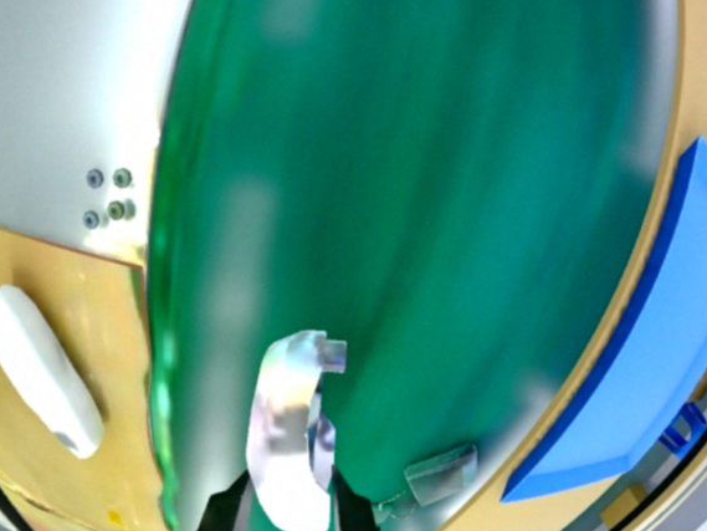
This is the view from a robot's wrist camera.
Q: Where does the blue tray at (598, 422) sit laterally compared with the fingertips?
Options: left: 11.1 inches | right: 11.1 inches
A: right: 11.1 inches
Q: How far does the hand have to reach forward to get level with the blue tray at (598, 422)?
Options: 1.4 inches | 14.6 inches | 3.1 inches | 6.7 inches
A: 3.1 inches
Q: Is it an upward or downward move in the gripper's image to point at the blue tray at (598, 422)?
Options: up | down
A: down
